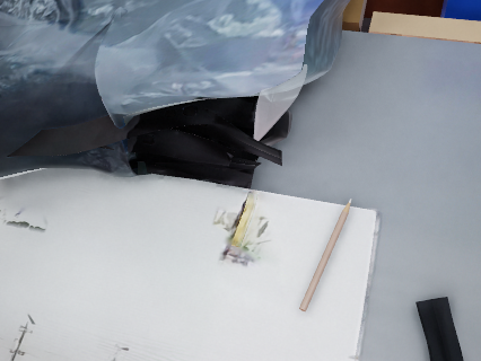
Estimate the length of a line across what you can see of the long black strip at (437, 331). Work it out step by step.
Real span ≈ 3.2 cm
Endpoints: (424, 335), (454, 327)
Apparent span = √((454 - 424)² + (335 - 327)²) = 31 px
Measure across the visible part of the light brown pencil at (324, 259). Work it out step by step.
Real span ≈ 13.6 cm
Endpoints: (301, 311), (351, 199)
Apparent span = √((351 - 301)² + (311 - 199)²) = 123 px
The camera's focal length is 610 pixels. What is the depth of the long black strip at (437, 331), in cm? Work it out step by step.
Distance from the camera = focal length × real span / apparent span = 610 × 3.2 / 31 = 63.0 cm
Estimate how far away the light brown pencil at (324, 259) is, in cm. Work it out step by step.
Distance from the camera = focal length × real span / apparent span = 610 × 13.6 / 123 = 67.4 cm
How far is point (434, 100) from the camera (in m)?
0.72
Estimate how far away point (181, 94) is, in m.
0.64
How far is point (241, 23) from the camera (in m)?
0.66
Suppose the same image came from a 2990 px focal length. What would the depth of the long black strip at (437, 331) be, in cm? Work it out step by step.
Distance from the camera = focal length × real span / apparent span = 2990 × 3.2 / 31 = 308.6 cm
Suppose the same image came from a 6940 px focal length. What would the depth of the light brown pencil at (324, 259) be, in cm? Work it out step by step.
Distance from the camera = focal length × real span / apparent span = 6940 × 13.6 / 123 = 767.3 cm
